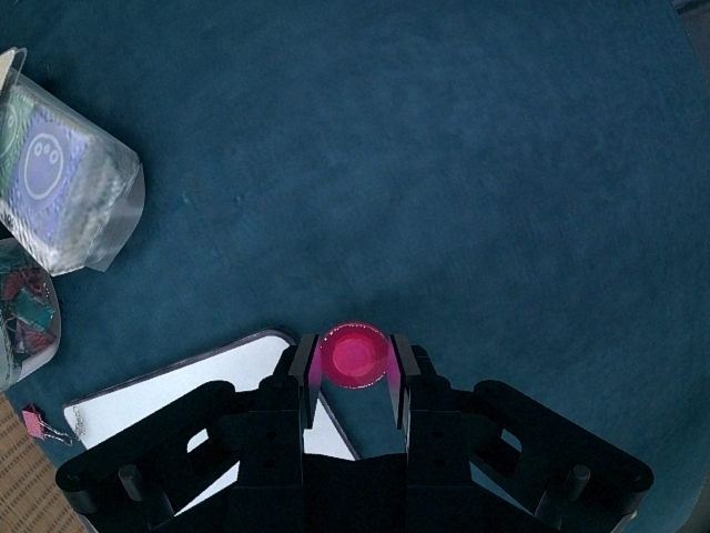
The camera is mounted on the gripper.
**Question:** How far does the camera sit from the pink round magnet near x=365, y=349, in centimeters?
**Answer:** approximately 13.5 cm

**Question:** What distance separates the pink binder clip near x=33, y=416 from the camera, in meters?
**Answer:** approximately 0.185 m

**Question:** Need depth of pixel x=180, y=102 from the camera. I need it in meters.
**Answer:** approximately 0.149 m

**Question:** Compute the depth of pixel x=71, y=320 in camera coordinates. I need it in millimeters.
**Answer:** approximately 175 mm

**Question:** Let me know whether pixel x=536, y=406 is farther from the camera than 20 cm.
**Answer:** no

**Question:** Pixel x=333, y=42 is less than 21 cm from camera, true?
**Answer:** yes

